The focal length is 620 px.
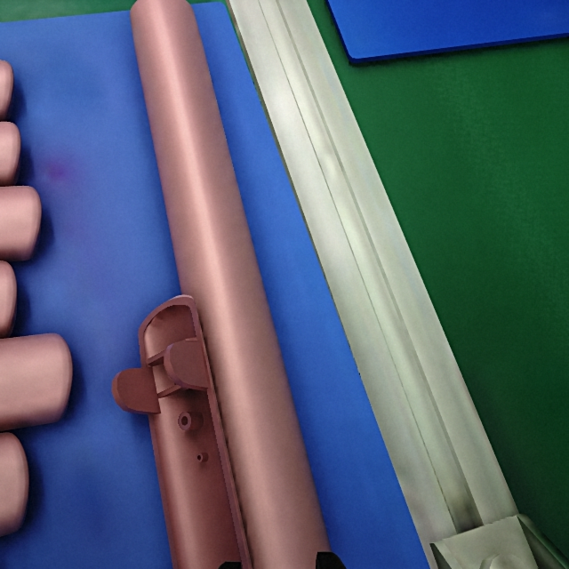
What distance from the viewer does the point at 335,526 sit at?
18.6cm

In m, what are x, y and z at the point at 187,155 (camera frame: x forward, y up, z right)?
(0.215, 0.045, -0.034)

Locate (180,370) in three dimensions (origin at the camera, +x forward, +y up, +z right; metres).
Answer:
(0.170, -0.024, -0.028)

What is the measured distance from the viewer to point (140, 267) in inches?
8.52

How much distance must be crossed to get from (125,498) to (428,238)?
158 millimetres

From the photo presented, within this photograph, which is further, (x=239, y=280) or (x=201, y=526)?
(x=239, y=280)

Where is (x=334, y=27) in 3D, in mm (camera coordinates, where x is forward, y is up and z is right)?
(310, 129, 25)

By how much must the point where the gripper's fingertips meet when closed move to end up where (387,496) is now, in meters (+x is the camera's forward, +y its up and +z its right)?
(0.088, -0.015, 0.033)

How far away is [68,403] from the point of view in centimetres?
18.7

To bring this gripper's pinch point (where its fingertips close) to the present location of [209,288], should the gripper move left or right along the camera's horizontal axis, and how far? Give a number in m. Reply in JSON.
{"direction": "left", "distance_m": 0.023}

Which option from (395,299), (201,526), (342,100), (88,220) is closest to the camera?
(201,526)

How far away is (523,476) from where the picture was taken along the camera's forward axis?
0.23 m

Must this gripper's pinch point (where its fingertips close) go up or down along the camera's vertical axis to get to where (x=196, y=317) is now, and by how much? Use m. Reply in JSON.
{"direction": "up", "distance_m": 0.041}

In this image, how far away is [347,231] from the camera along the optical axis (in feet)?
0.84

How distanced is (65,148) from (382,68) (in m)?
0.16

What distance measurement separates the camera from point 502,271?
0.856 feet

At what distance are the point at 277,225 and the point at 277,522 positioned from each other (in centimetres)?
10.6

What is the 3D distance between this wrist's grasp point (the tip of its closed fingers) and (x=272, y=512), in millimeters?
69

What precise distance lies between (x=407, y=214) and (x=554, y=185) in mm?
73

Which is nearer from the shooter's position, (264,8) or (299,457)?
(299,457)

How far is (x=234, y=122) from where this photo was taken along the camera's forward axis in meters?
0.25

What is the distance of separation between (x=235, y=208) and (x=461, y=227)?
0.11m

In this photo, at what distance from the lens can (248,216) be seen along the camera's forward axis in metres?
0.23

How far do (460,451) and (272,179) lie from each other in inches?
4.81

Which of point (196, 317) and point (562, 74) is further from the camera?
point (562, 74)

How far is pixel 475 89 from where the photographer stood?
30.2 centimetres

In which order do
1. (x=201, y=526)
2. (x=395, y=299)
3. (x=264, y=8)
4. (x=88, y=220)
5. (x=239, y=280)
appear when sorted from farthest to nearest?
(x=264, y=8) > (x=395, y=299) > (x=88, y=220) > (x=239, y=280) > (x=201, y=526)
